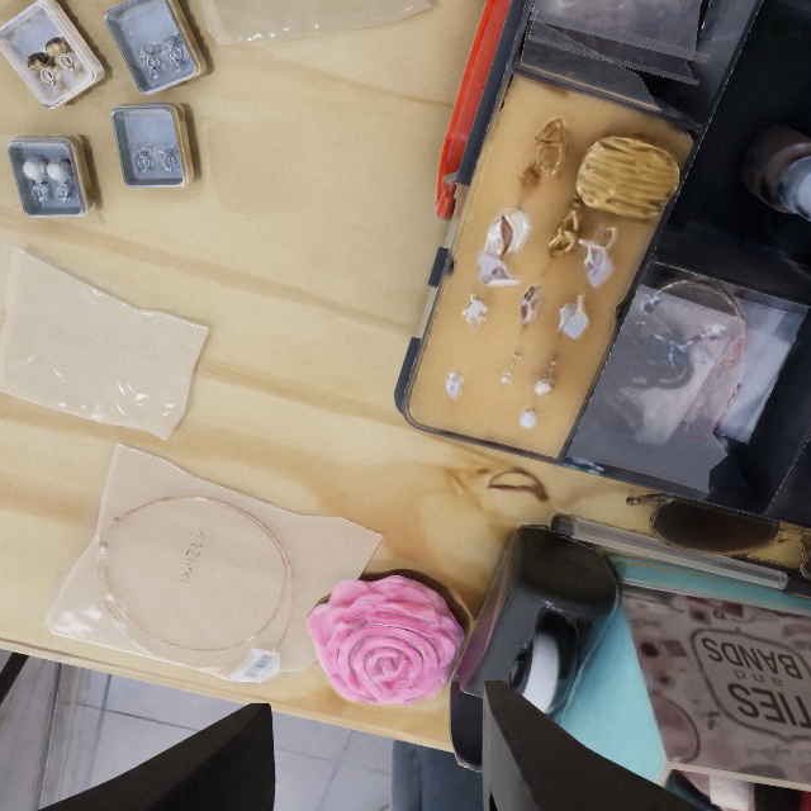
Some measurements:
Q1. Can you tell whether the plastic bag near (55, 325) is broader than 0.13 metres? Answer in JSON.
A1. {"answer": false}

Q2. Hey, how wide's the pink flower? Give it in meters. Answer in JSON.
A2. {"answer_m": 0.064}

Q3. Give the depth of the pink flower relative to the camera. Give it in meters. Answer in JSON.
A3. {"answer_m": 0.346}

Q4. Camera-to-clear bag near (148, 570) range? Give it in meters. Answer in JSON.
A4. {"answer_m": 0.344}

